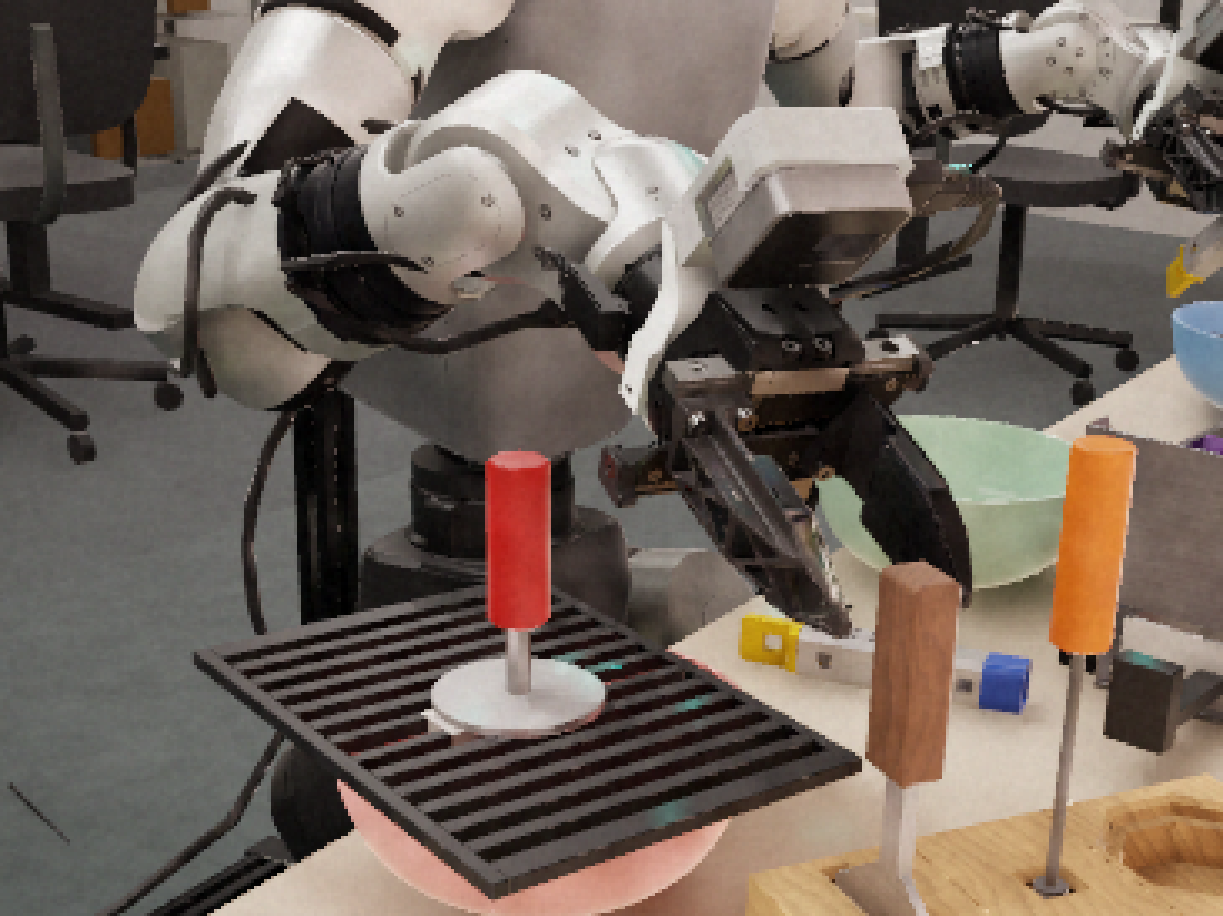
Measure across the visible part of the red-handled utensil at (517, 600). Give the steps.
True span ≈ 8.2 cm
Endpoints: (517, 452), (517, 738)
Apparent span = 738 - 452 = 286 px
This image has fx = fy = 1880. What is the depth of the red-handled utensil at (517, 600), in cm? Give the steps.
Distance = focal length × true span / apparent span = 1880 × 8.2 / 286 = 53.9 cm
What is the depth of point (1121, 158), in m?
1.024
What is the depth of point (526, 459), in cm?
53.9
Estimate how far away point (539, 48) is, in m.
0.805
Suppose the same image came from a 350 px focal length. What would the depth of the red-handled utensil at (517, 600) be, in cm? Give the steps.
Distance = focal length × true span / apparent span = 350 × 8.2 / 286 = 10.0 cm
